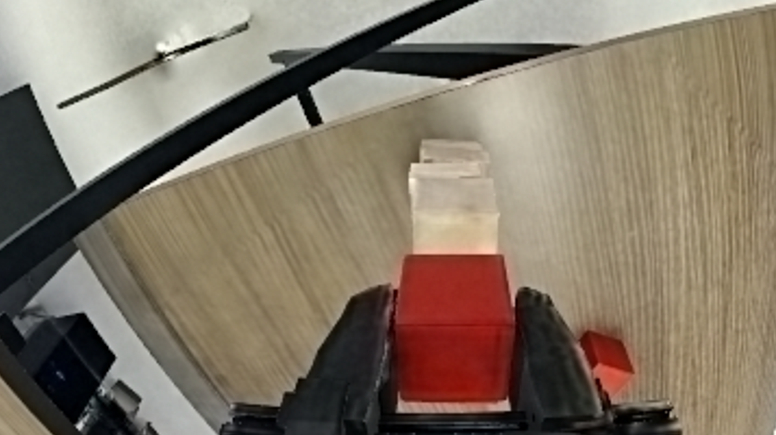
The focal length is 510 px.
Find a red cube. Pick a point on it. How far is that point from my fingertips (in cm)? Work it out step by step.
Where the fingertips would meet: at (453, 320), depth: about 13.9 cm
Red cube: at (457, 333), depth: about 11.8 cm
Ahead = object depth - fingertip depth = 11.8 - 13.9 = -2.1 cm
Right of the fingertips: about 0.1 cm
Down from the fingertips: about -0.2 cm
Straight-line distance = sqrt(ahead^2 + right^2 + down^2) = sqrt((-2.1)^2 + 0.1^2 + (-0.2)^2) = 2.1 cm
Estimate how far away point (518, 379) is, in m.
0.12
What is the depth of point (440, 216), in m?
0.17
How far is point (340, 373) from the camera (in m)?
0.10
